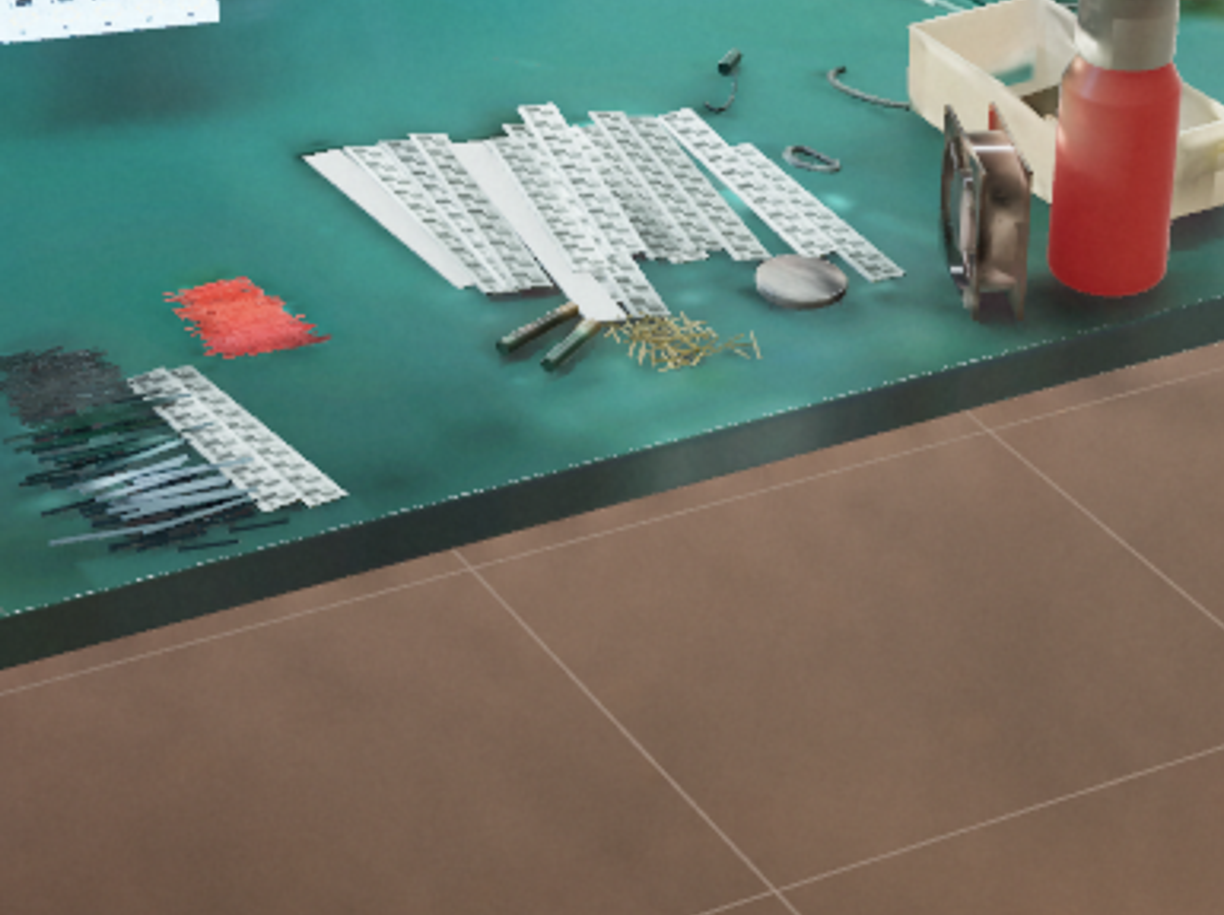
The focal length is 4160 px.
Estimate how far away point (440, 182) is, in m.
3.184
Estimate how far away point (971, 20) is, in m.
3.364
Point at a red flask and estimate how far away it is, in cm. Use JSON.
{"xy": [1095, 154], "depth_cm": 303.6}
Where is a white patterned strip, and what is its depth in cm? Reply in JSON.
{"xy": [872, 258], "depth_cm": 311.7}
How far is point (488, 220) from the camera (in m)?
3.127
